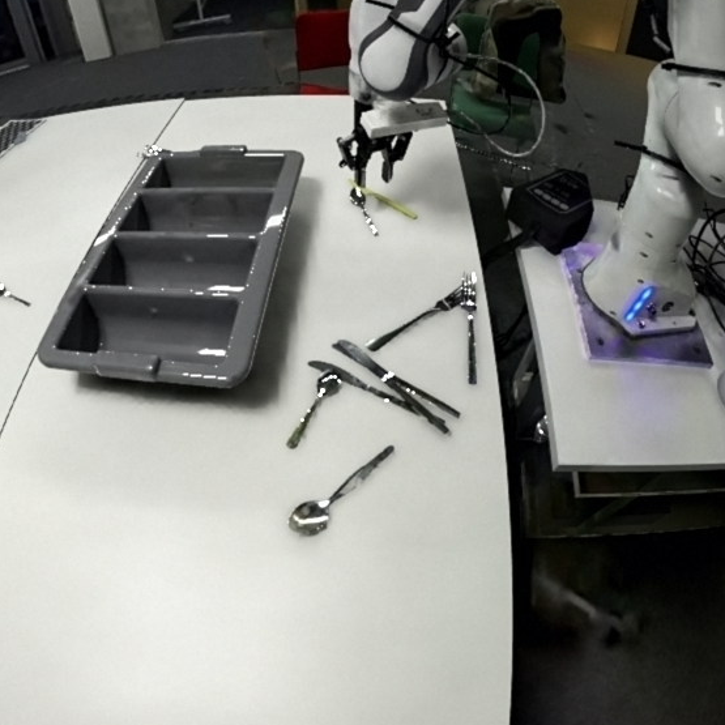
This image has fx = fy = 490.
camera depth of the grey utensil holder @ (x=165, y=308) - 26.5 inches
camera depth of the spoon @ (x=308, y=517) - 22.7 inches
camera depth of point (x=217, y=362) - 27.6 inches
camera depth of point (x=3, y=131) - 47.5 inches
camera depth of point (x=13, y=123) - 48.6 inches
